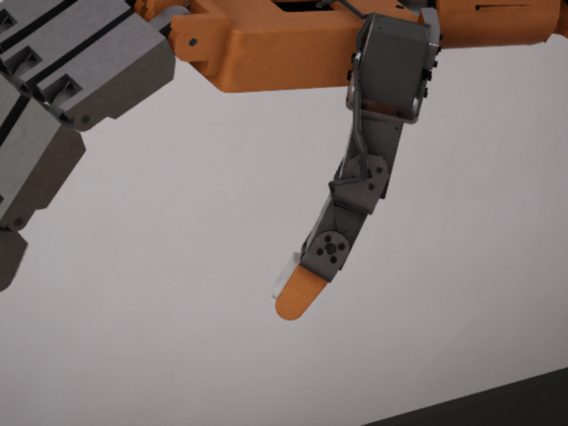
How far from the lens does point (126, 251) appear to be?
218.8cm

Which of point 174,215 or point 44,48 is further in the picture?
point 174,215

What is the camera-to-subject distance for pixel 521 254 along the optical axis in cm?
246.6

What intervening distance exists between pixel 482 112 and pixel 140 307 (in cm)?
36.3

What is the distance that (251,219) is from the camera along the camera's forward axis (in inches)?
88.60

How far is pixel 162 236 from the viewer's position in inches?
86.69

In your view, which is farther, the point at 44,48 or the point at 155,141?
the point at 155,141

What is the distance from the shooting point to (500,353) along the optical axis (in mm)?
2516

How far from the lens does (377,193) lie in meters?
1.395

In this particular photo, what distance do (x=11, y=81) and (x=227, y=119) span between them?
2.656ft

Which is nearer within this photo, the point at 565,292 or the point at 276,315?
the point at 276,315

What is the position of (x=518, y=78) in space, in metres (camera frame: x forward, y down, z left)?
(2.351, -0.120, -0.209)

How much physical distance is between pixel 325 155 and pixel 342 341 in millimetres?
207

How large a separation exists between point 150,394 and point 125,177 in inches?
9.01

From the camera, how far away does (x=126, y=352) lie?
224.2cm

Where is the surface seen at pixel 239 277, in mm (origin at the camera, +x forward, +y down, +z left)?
(2275, 56, 39)

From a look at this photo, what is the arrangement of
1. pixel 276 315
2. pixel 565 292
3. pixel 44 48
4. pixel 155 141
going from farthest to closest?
pixel 565 292, pixel 276 315, pixel 155 141, pixel 44 48

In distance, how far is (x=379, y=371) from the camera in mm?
2432

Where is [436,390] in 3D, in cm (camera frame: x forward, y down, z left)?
(249.0, 16.8, -14.4)

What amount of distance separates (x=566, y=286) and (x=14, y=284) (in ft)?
2.046

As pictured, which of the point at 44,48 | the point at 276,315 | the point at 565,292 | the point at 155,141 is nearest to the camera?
the point at 44,48

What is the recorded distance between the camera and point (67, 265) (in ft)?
7.083

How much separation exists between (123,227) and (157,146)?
0.075 m
